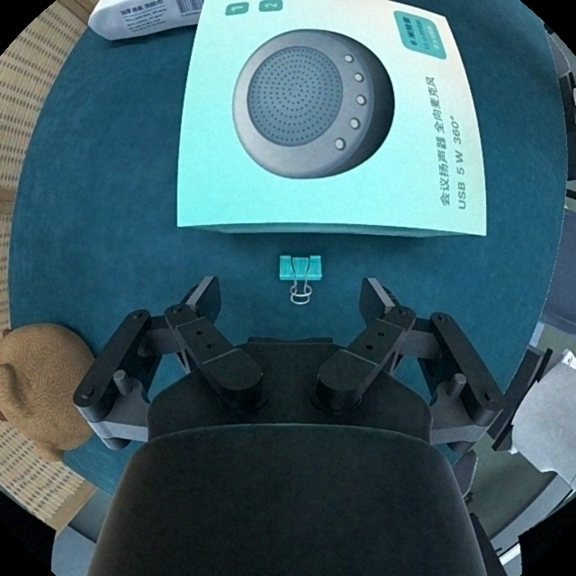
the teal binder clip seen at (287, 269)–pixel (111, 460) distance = 40.1 centimeters
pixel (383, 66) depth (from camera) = 9.4 centimeters
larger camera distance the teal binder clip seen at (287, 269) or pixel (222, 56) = the teal binder clip seen at (287, 269)
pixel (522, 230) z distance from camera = 18.7 centimeters
